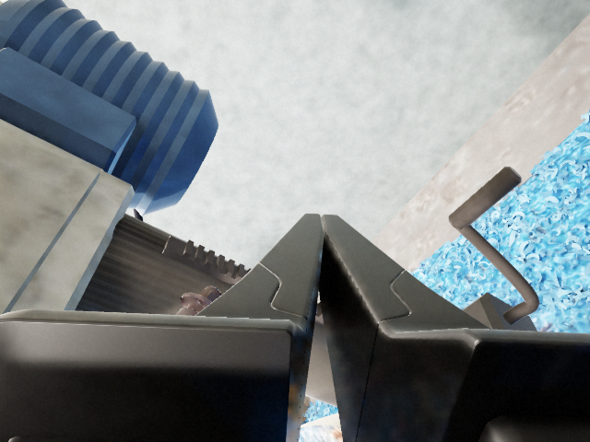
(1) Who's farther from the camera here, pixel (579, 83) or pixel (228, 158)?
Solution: pixel (228, 158)
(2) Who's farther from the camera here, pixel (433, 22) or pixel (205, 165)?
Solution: pixel (205, 165)
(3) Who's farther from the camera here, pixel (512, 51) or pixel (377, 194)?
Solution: pixel (377, 194)
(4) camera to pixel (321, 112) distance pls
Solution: 1.26 m
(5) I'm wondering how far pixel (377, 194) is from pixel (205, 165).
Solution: 0.58 m
